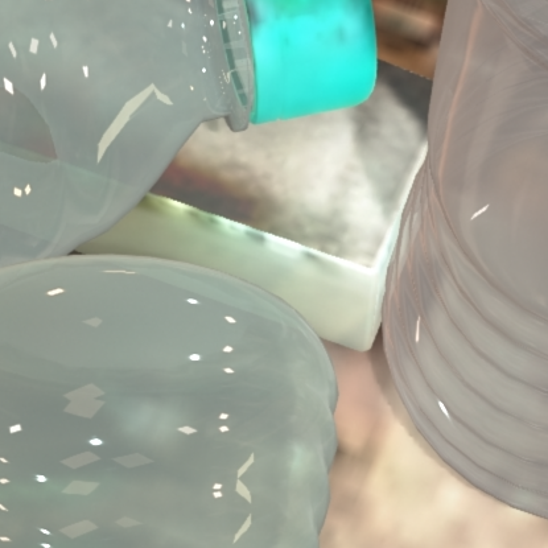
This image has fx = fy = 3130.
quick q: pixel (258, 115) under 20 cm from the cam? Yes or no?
No

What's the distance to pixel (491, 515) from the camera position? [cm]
Roughly 47.1 cm

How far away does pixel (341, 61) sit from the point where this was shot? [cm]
Roughly 43.2 cm

